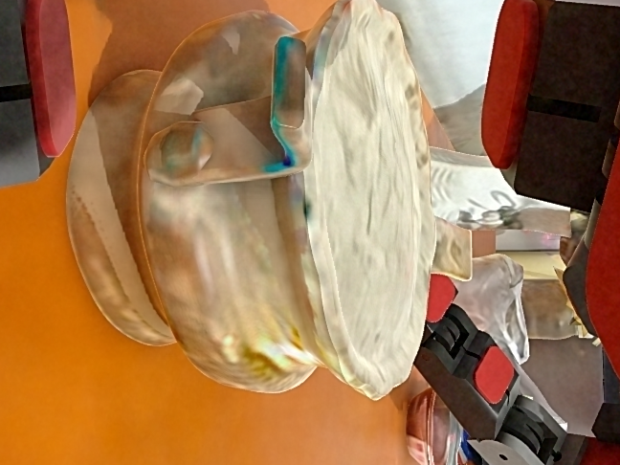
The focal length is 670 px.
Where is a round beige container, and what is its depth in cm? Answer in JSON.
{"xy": [283, 144], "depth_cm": 18.6}
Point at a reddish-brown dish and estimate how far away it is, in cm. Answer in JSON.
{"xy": [421, 425], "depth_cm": 68.3}
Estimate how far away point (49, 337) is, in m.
0.259
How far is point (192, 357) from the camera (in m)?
0.256
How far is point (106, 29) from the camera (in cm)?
29.4
